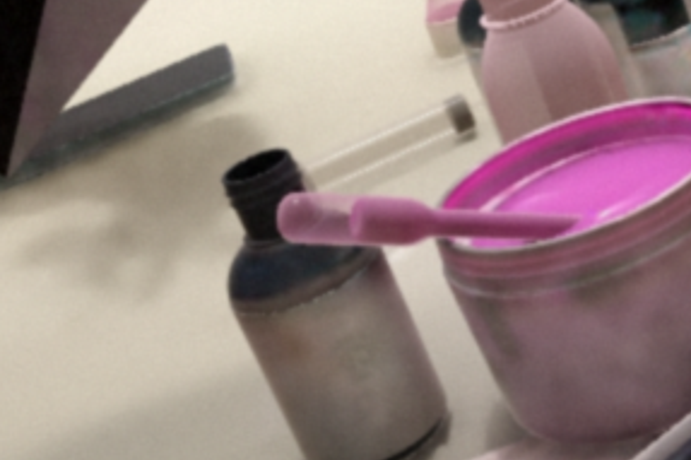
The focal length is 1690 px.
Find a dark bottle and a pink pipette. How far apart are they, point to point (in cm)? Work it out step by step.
Dark bottle: at (335, 362), depth ~ 49.7 cm
Pink pipette: at (328, 220), depth ~ 46.0 cm
Gap in the image plane ~ 4.2 cm
Depth gap = 49.7 - 46.0 = 3.7 cm
Distance = sqrt(gap in the image plane**2 + depth gap**2) = sqrt(4.2**2 + 3.7**2) = 5.6 cm
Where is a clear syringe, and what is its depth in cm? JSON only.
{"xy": [345, 169], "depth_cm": 73.8}
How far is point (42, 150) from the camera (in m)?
0.953
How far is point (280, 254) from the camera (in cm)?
49.4
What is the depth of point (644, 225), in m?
0.453
